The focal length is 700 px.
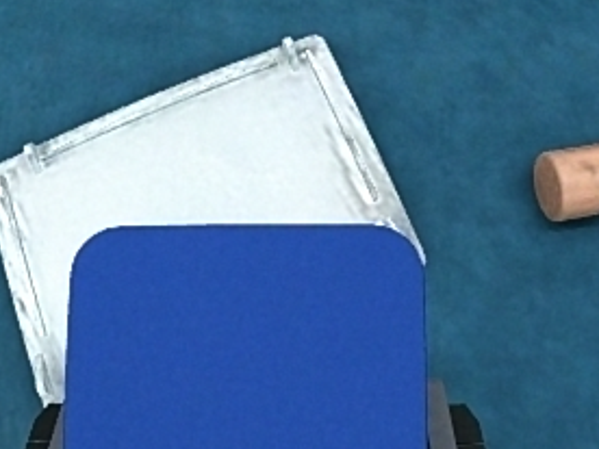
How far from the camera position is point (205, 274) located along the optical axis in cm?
11.3

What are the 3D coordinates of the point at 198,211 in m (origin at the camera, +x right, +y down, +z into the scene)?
(-0.036, -0.005, 0.249)

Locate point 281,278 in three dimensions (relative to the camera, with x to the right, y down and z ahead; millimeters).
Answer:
(-3, 9, 113)

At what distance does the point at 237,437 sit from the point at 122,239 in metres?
0.038

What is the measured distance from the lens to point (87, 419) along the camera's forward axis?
10.6 centimetres

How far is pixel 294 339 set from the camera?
110 millimetres

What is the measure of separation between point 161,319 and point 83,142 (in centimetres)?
16.3

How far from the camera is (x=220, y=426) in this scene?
0.348 ft

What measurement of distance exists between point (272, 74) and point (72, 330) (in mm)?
173

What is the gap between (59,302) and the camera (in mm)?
240

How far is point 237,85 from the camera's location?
0.262 meters

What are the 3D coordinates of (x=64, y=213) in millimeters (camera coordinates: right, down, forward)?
(-87, -6, 249)

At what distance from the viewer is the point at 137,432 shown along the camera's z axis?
4.16 inches

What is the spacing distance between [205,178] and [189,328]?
0.481ft

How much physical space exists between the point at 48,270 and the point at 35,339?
0.026 metres

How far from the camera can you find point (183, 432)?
0.347 ft

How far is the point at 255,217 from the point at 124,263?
0.135 m

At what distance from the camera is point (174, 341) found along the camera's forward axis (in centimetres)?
11.0
